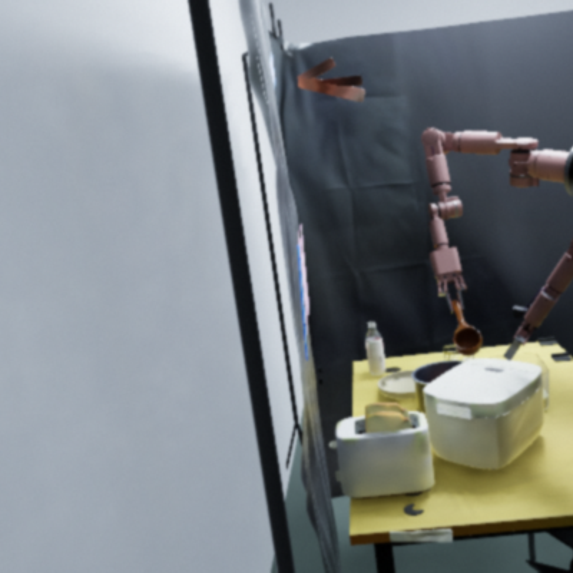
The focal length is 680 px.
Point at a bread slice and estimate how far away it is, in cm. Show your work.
Position in the image: (387, 421)
Edge pixels: (365, 423), (409, 418)
Span in pixels = sqrt((409 - 365)^2 + (423 - 418)^2) = 44 px
True span: about 10.3 cm
Distance from the camera = focal length * true span / span in pixels = 680 * 10.3 / 44 = 159.2 cm
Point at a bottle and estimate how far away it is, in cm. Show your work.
Position in the image: (380, 368)
Edge pixels: (371, 322), (378, 375)
Span in pixels = sqrt((378 - 371)^2 + (375 - 322)^2) = 53 px
True span: about 19.2 cm
Distance from the camera = focal length * true span / span in pixels = 680 * 19.2 / 53 = 246.3 cm
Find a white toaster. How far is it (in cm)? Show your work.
Position in the image: (366, 466)
Edge pixels: (338, 460), (430, 450)
Span in pixels = sqrt((430 - 338)^2 + (460 - 450)^2) = 93 px
True span: about 21.8 cm
Distance from the camera = focal length * true span / span in pixels = 680 * 21.8 / 93 = 159.4 cm
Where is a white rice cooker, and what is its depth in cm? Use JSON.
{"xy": [473, 404], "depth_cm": 163.4}
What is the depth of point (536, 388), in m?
1.752
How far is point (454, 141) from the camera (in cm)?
226.7
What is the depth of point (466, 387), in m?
1.722
